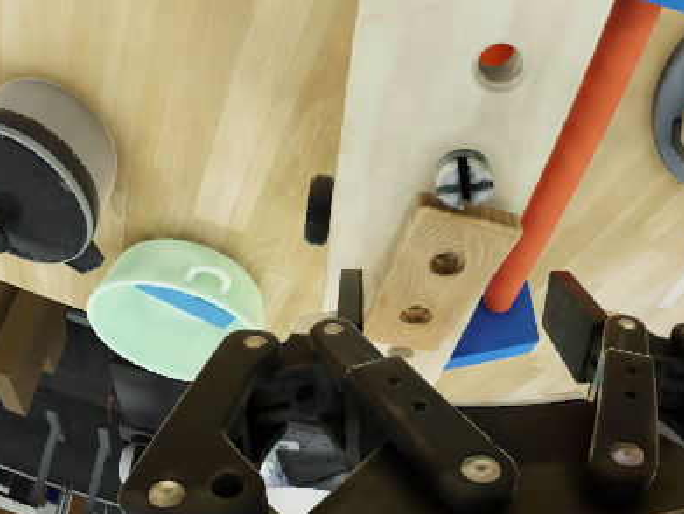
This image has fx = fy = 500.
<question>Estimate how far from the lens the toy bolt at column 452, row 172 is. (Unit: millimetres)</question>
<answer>around 152 millimetres</answer>
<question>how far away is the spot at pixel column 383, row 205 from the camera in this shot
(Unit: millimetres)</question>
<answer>around 178 millimetres</answer>
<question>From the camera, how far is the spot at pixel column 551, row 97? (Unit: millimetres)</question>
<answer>around 138 millimetres</answer>
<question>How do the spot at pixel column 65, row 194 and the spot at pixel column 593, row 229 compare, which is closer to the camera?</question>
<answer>the spot at pixel column 65, row 194</answer>
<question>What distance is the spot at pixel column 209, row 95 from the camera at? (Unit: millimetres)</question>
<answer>around 282 millimetres</answer>
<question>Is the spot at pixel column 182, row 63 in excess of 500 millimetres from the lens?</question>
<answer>no</answer>
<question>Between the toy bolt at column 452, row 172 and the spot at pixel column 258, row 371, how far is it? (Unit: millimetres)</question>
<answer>around 87 millimetres</answer>
